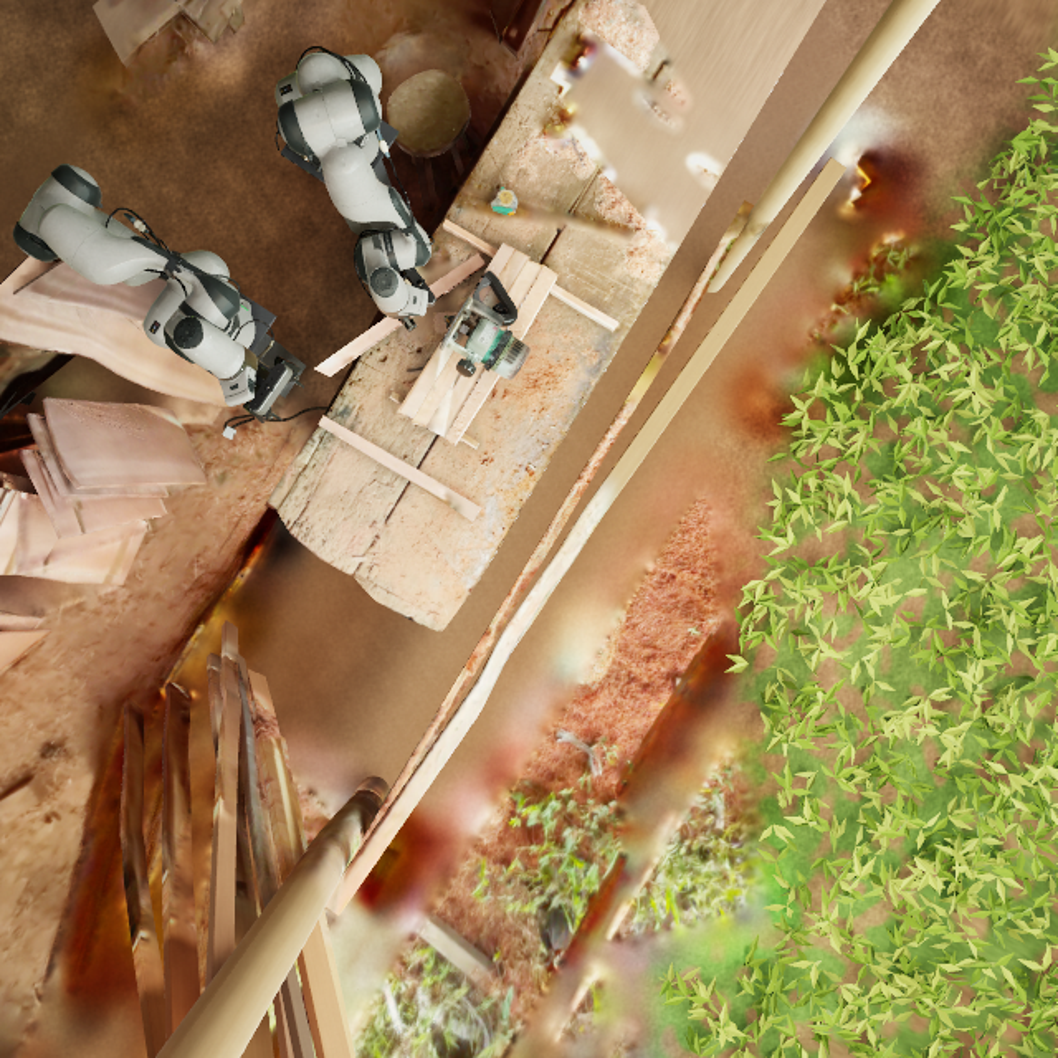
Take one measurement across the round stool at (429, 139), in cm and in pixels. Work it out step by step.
Real size ≈ 20.7 cm
Endpoints: (405, 150), (469, 123)
Apparent size = √((469 - 405)² + (150 - 123)²) = 69 px
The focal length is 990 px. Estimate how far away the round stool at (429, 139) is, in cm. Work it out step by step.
Depth = focal length · real size / apparent size = 990 · 20.7 / 69 = 297.0 cm
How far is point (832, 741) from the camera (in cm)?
330.9
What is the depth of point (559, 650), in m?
3.316
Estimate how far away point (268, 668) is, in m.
3.413
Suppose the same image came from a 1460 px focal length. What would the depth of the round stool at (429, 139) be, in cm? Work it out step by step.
Depth = focal length · real size / apparent size = 1460 · 20.7 / 69 = 438.0 cm
